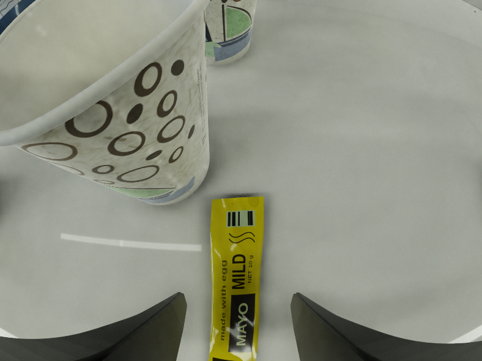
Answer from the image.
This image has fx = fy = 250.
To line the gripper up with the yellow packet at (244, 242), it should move 0.3 cm to the right and 0.6 cm up.
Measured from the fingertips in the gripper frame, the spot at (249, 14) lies 0.7 cm to the right, 12.5 cm up and 12.1 cm forward.
